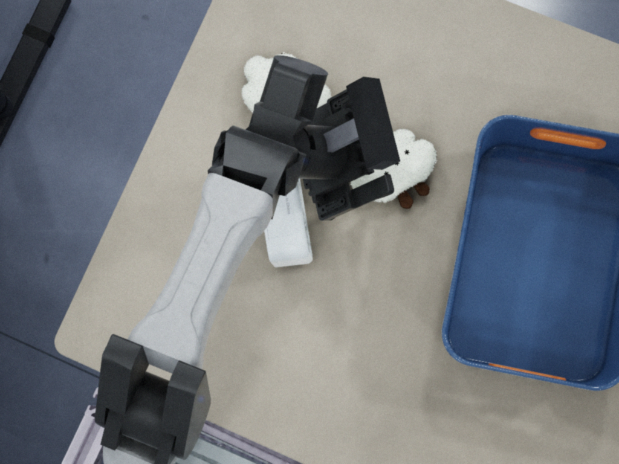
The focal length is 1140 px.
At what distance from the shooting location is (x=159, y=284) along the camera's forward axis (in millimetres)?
1347

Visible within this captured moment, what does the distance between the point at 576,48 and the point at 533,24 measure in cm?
5.9

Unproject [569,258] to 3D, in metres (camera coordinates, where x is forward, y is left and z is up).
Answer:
(1.317, -0.301, -0.030)

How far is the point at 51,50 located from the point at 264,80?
1154mm

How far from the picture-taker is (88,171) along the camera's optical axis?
2.32 m

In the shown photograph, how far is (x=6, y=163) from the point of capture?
7.645ft

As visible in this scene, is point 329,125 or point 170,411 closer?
point 170,411

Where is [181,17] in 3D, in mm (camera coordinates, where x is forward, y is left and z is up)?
(2356, 266, 445)

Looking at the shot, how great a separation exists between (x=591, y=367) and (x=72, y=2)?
149.6 centimetres

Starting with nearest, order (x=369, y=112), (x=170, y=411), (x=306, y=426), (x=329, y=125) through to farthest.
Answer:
(x=170, y=411) → (x=369, y=112) → (x=329, y=125) → (x=306, y=426)

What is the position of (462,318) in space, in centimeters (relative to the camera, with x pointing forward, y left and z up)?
(131.4, -17.6, -10.0)

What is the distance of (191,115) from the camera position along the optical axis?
4.523 ft

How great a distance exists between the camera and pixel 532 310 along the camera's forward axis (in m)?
1.31

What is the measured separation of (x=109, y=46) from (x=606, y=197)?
4.350ft

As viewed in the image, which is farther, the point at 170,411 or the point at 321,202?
the point at 321,202

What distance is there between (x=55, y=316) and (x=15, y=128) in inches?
15.75

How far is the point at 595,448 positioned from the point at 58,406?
4.142ft

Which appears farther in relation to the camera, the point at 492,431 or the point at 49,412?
the point at 49,412

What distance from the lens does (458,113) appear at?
135.7 centimetres

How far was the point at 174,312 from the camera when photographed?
1008 millimetres

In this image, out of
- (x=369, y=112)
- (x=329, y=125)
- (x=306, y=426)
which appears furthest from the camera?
(x=306, y=426)

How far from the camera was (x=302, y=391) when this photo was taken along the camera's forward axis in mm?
1315

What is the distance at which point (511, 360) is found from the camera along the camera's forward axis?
1.30m
